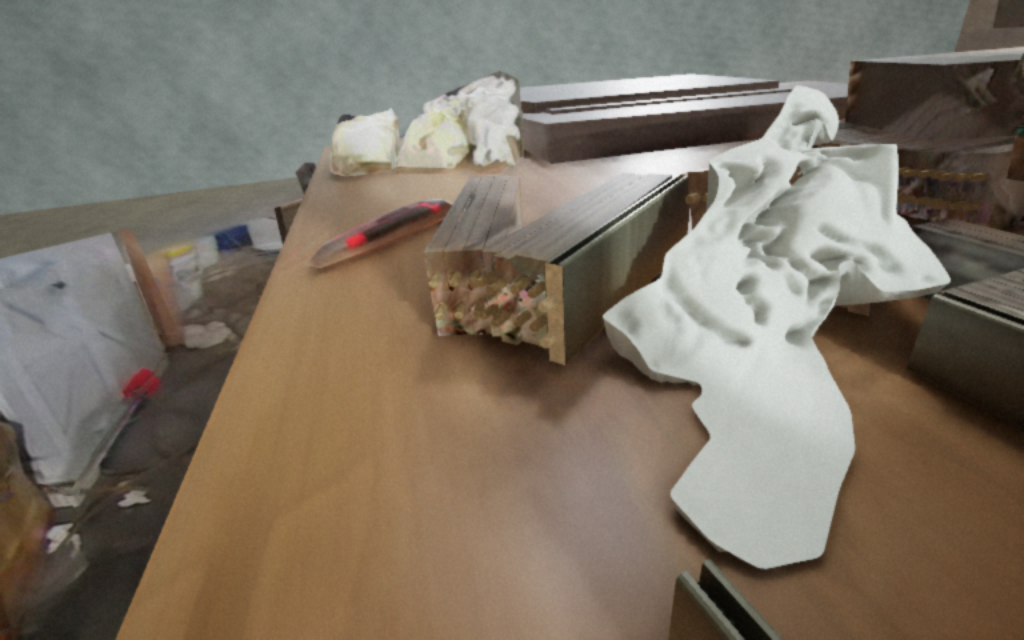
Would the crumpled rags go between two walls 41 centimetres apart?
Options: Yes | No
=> Yes
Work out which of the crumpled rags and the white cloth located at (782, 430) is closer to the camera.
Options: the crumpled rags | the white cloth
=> the white cloth
